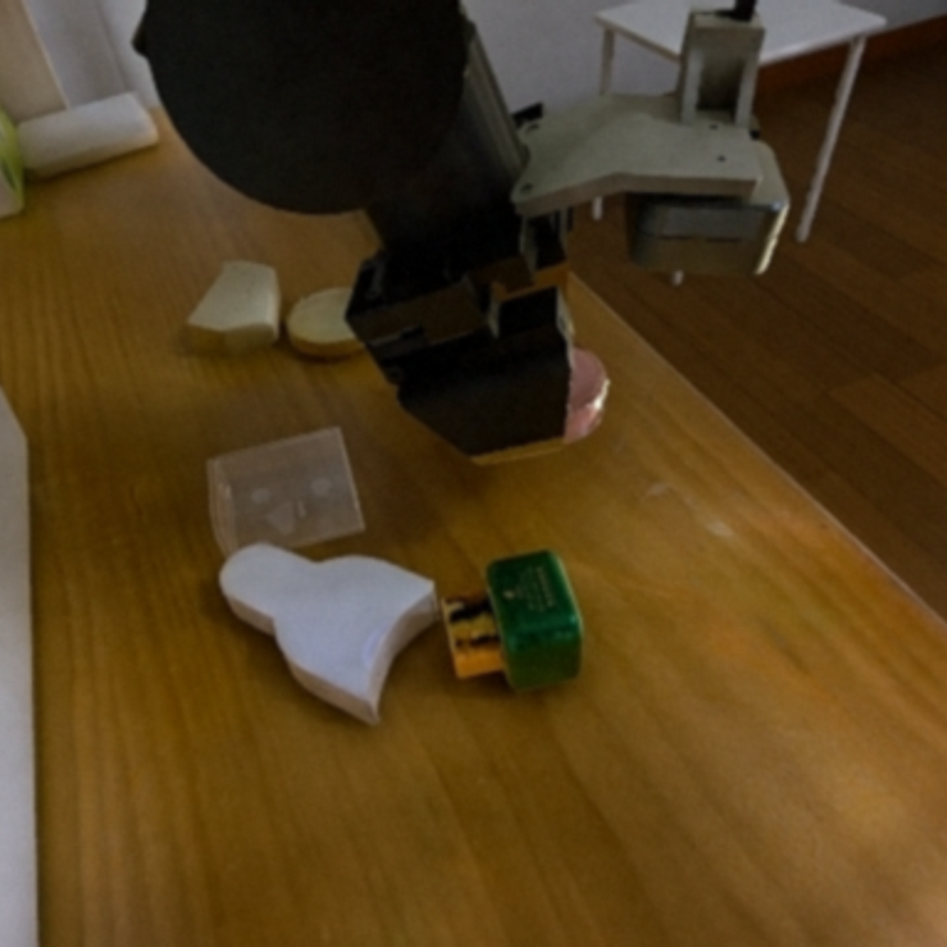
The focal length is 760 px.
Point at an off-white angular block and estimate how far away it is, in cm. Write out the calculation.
Position in the image: (230, 311)
Edge pixels: (194, 309), (278, 309)
Apparent size = 278 - 194 = 84 px
Real size ≈ 4.7 cm
Distance = focal length · real size / apparent size = 760 · 4.7 / 84 = 42.5 cm
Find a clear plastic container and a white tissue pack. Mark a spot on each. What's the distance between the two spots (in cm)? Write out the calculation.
Clear plastic container: at (270, 511), depth ≈ 31.7 cm
White tissue pack: at (80, 146), depth ≈ 64.3 cm
Gap in the image plane ≈ 36.8 cm
Depth gap = 64.3 - 31.7 = 32.6 cm
Distance = √(gap in the image plane² + depth gap²) = √(36.8² + 32.6²) = 49.2 cm
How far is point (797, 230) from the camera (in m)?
1.759
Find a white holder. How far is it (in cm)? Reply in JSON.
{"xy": [356, 622], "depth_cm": 28.6}
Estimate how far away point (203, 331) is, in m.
0.431
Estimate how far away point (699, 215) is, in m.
0.217
